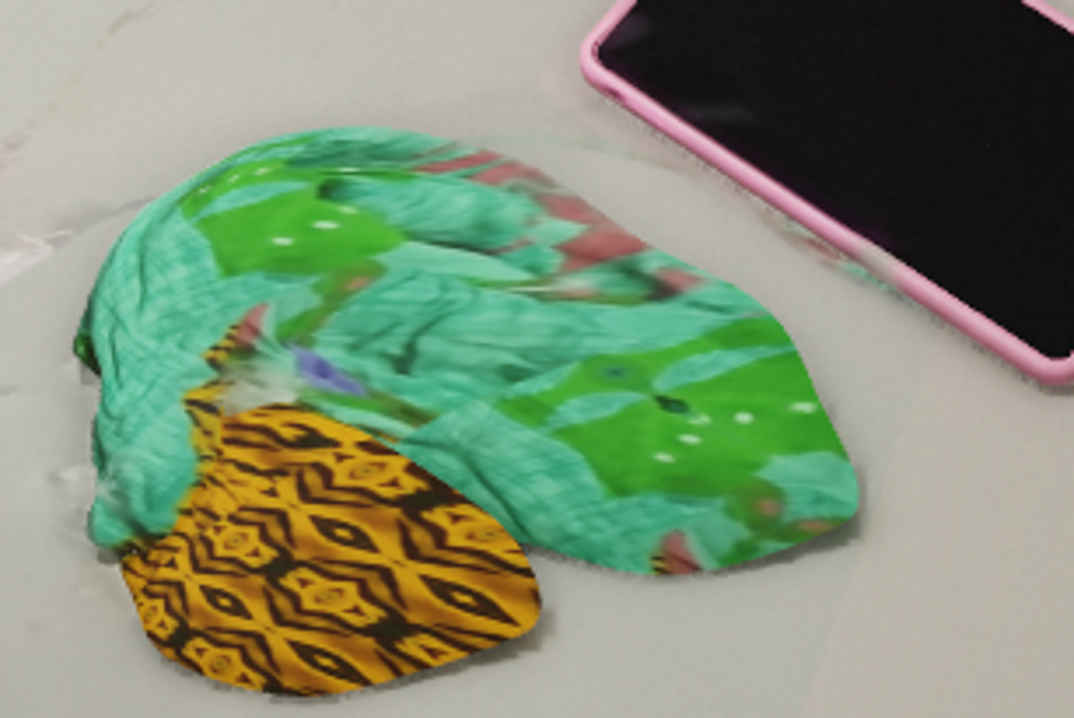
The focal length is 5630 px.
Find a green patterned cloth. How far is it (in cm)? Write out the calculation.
Pixel: (453, 278)
Opposite edges: (77, 332), (804, 362)
Size in the image = √((804 − 77)² + (362 − 332)²) = 728 px
True size ≈ 29.0 cm
Distance = focal length × true size ÷ size in the image = 5630 × 29.0 ÷ 728 = 224.3 cm
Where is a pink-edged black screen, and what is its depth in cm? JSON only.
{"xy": [928, 57], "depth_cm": 237.4}
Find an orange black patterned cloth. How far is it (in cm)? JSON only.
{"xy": [246, 576], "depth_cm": 216.8}
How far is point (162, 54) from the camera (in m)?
2.362
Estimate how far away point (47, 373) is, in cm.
224.8
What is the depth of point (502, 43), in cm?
237.8
